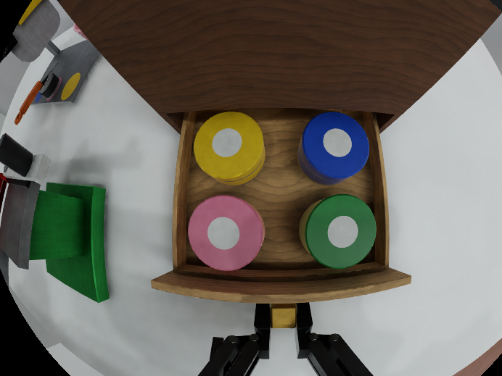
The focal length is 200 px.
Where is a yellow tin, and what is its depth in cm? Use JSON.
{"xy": [240, 151], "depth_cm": 10.2}
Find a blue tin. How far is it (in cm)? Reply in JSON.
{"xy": [319, 159], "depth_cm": 10.1}
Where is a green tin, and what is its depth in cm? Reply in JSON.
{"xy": [336, 216], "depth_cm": 9.3}
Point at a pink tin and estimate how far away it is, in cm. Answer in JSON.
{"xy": [224, 234], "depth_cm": 9.1}
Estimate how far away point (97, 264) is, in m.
0.106
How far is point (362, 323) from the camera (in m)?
0.110
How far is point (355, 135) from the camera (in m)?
0.104
